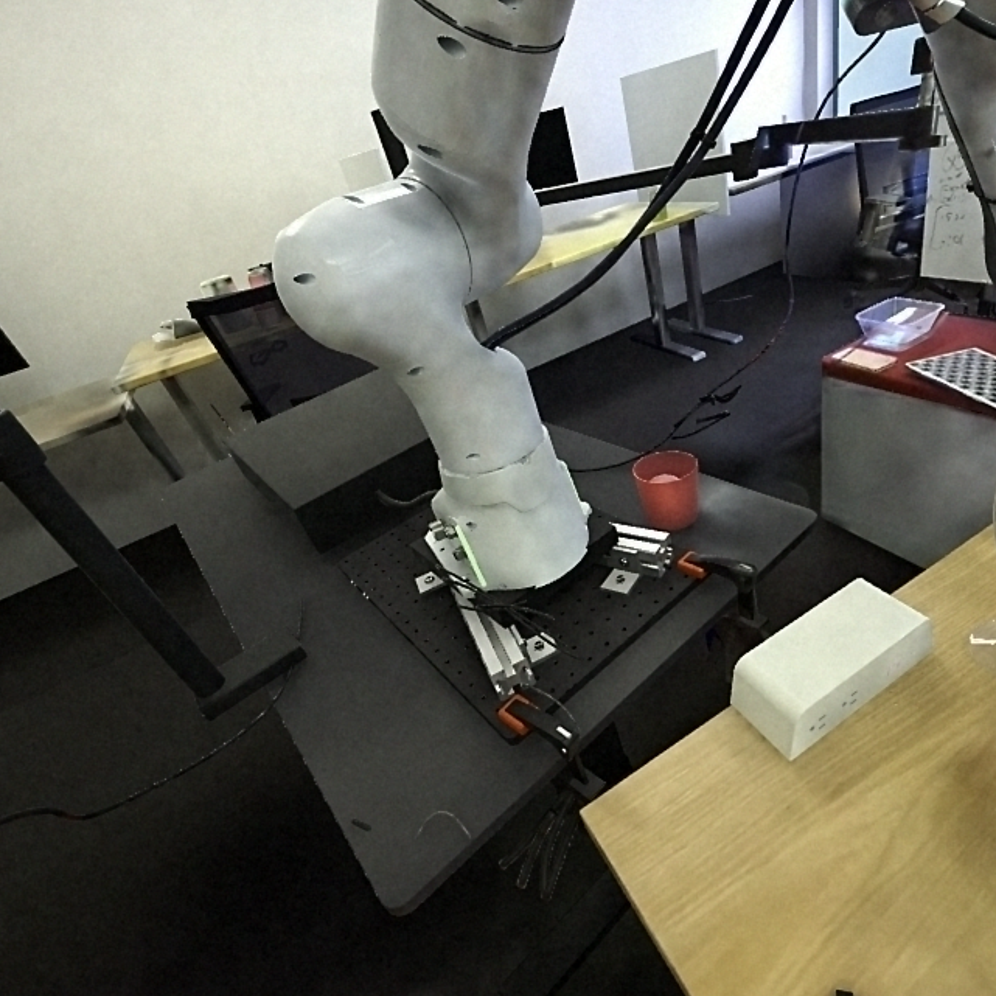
Question: Which of the red cup @ <667, 511> and the calibration board @ <995, 379> is at the front, depth-wise?
Answer: red cup

Question: I need the length of the white box @ <824, 661>. [cm] Leave out the unit.
Answer: 18.3

Question: Please determine how far apart the clear tub @ <878, 317> and the white box @ <824, 661> are. [cm] Leave out the unit.
Answer: 141.0

